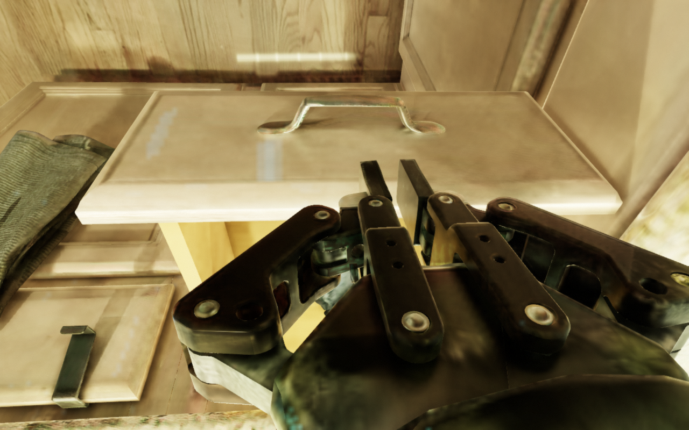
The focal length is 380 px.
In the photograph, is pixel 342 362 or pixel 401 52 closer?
pixel 342 362

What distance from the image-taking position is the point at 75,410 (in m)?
0.389

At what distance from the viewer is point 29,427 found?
13.60 inches

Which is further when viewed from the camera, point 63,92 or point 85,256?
point 63,92

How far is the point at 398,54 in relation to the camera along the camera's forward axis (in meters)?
1.010

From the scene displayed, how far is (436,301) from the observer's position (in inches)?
3.47

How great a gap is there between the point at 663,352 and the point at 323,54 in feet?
3.399

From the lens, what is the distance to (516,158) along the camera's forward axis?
244mm

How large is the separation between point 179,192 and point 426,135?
163 millimetres

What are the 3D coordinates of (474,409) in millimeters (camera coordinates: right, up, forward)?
(14, -22, 42)

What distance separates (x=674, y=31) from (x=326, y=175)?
0.199 m

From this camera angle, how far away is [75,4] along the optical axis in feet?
2.906

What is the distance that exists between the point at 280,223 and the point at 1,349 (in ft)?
1.115

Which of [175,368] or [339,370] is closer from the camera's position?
[339,370]

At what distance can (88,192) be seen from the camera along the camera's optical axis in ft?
0.694

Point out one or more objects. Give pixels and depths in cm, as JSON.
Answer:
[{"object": "dark hook", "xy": [63, 387], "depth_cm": 37.9}]

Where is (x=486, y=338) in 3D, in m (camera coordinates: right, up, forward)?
(0.030, -0.026, 0.079)

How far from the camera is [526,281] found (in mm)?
84
